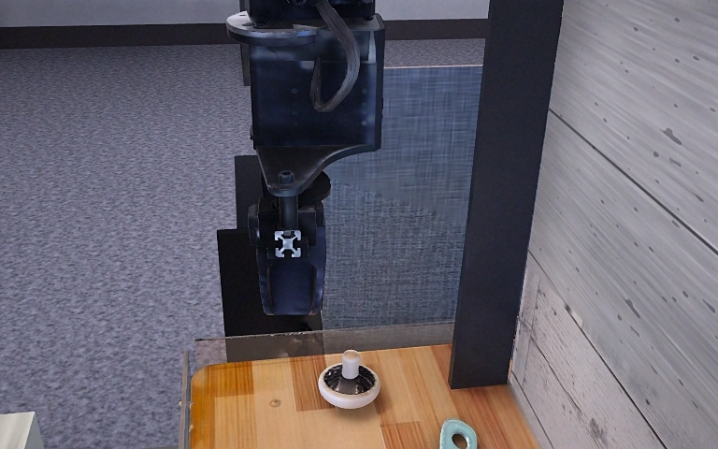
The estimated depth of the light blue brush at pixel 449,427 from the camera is 2 feet.
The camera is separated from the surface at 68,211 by 7 feet.
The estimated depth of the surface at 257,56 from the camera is 1 foot.
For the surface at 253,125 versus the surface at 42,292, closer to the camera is the surface at 253,125.
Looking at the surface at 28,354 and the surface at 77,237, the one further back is the surface at 77,237.
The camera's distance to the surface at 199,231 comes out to 6 feet.
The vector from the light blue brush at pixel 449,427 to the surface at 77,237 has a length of 5 feet.
